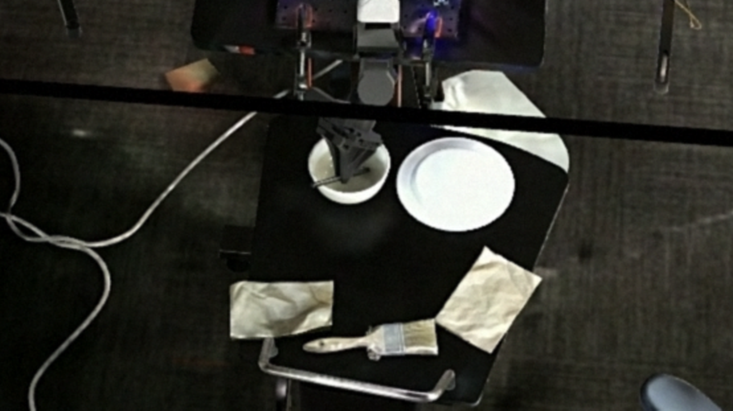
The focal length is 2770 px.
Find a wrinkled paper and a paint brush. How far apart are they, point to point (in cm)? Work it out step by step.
Wrinkled paper: pixel (479, 321), depth: about 437.3 cm
Paint brush: pixel (414, 342), depth: about 433.5 cm
Gap in the image plane: about 10.7 cm
Depth gap = 437.3 - 433.5 = 3.8 cm
Straight-line distance = sqrt(gap in the image plane^2 + depth gap^2) = sqrt(10.7^2 + 3.8^2) = 11.4 cm
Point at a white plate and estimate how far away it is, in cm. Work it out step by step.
Location: (484, 181)
Opposite edges: (396, 184), (514, 184)
Apparent size = 514 - 396 = 118 px
True size: about 19.3 cm
Distance = focal length * true size / apparent size = 2770 * 19.3 / 118 = 453.1 cm
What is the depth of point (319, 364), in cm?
432.6
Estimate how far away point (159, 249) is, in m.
5.32
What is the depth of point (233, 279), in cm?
527.8
